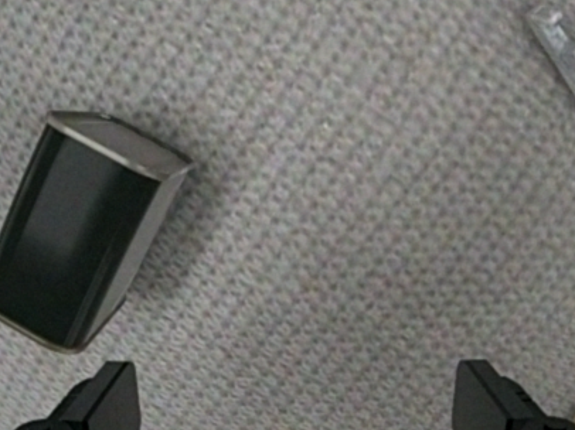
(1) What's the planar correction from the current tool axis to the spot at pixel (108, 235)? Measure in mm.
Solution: Move 69 mm left and 33 mm up.
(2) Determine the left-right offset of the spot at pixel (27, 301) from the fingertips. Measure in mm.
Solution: Approximately 105 mm left.
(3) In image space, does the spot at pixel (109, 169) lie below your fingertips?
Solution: No.
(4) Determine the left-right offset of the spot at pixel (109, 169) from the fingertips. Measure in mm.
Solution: Approximately 67 mm left.
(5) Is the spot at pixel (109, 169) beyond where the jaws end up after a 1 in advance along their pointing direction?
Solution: yes
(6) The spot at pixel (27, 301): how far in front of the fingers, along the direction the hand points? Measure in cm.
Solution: About 5.8 cm.
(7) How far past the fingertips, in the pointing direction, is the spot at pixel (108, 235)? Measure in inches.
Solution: Close to 2.3 in.
